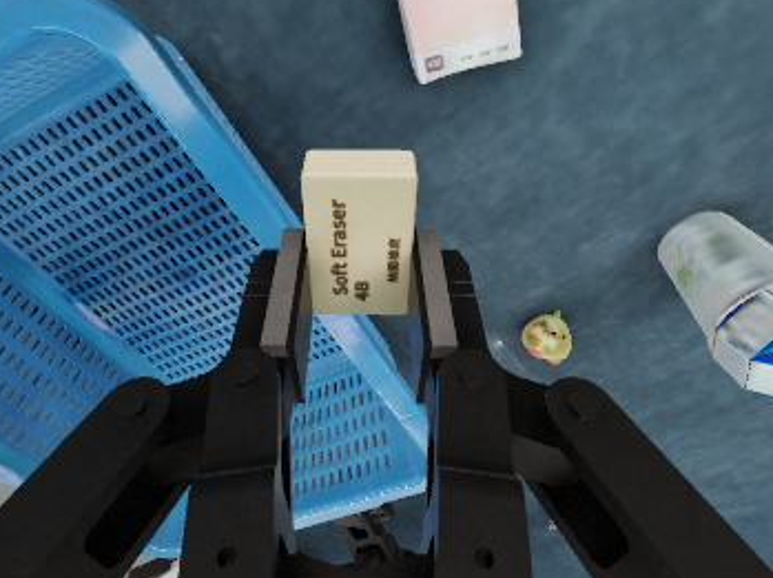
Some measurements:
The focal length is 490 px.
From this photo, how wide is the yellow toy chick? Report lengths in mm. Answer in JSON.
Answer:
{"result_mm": 33}
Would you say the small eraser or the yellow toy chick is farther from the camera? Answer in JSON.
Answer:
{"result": "yellow toy chick"}
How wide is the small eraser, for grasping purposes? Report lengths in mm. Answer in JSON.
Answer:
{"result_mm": 25}
